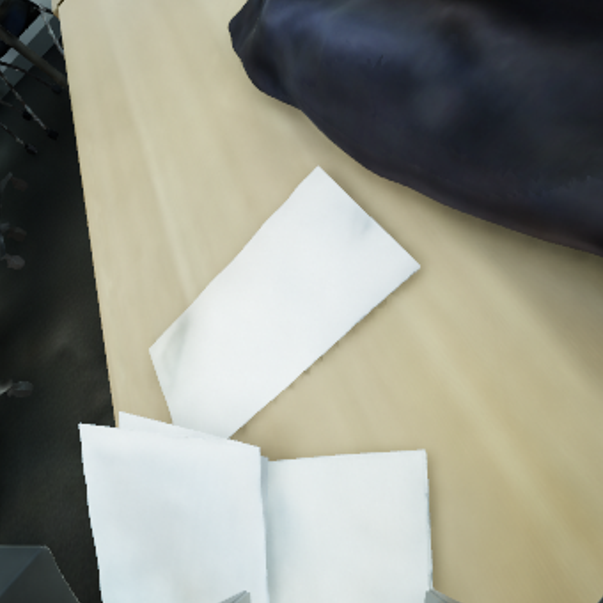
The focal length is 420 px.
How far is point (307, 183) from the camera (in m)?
0.297
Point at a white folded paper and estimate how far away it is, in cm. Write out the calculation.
Pixel: (304, 282)
Edge pixels: (172, 417), (368, 216)
Span in pixels = sqrt((368 - 172)^2 + (417 - 216)^2) = 281 px
Real span ≈ 19.3 cm
Depth = focal length * real span / span in pixels = 420 * 19.3 / 281 = 28.8 cm
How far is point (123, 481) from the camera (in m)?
0.244
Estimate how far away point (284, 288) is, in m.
0.282
